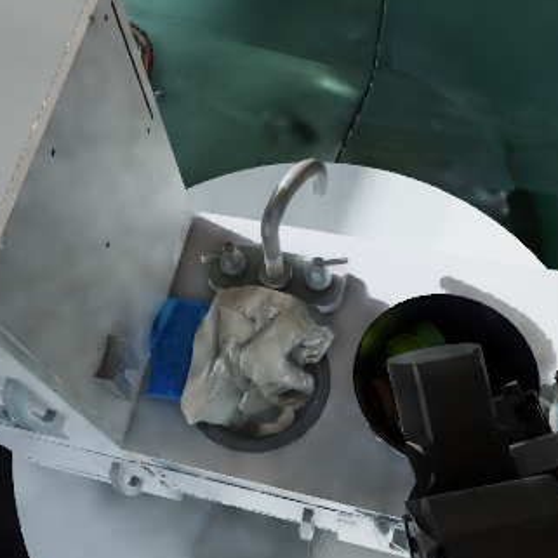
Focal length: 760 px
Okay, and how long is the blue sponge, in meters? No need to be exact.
~0.12 m

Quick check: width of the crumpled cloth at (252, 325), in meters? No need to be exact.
~0.14 m

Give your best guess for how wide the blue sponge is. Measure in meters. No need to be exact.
~0.05 m

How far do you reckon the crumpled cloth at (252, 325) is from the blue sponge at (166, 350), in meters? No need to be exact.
~0.10 m

